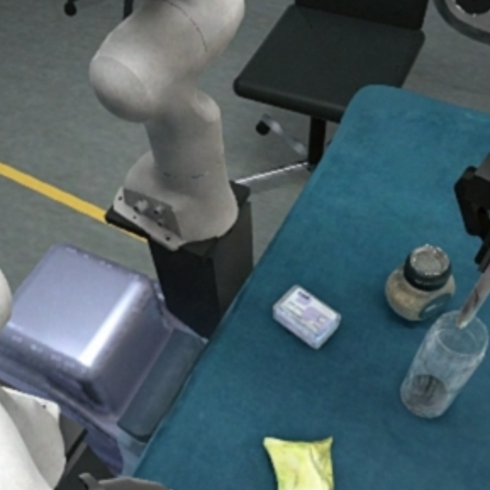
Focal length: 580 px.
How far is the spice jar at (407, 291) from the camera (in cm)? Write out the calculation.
Physical size ≈ 9.1 cm
Endpoints: (385, 286), (447, 301)
Size in pixels = √((447 − 385)² + (301 − 286)²) = 64 px
Depth = focal length × physical size / size in pixels = 580 × 9.1 / 64 = 82.5 cm
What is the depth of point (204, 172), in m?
0.87
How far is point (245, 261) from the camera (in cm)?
114.2
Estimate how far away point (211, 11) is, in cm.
70.6
